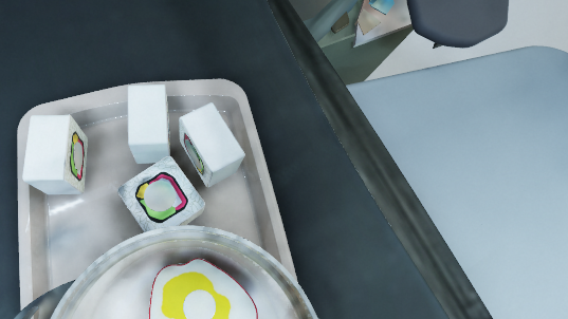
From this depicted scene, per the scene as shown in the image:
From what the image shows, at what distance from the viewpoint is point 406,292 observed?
0.227 meters

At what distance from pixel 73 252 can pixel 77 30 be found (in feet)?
0.528

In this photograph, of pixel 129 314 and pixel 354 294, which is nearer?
pixel 129 314

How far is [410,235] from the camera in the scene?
24.2cm

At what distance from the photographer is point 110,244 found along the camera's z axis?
0.178 meters

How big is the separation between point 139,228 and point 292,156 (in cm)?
11.2

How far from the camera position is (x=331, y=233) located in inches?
8.84

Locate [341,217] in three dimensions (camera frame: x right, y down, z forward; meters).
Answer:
(0.032, 0.038, 0.230)

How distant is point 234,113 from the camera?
8.82 inches

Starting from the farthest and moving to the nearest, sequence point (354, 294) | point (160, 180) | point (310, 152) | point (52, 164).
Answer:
point (310, 152), point (354, 294), point (160, 180), point (52, 164)

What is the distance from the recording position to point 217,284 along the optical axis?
0.545ft

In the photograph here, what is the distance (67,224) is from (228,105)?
0.129 m

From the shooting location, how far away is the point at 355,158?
0.249 m

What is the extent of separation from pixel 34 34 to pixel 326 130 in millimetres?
222

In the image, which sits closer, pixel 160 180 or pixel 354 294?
pixel 160 180

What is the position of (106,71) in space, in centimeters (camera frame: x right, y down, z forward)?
(-12.8, -6.3, 21.3)

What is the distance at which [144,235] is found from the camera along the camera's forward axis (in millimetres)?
132
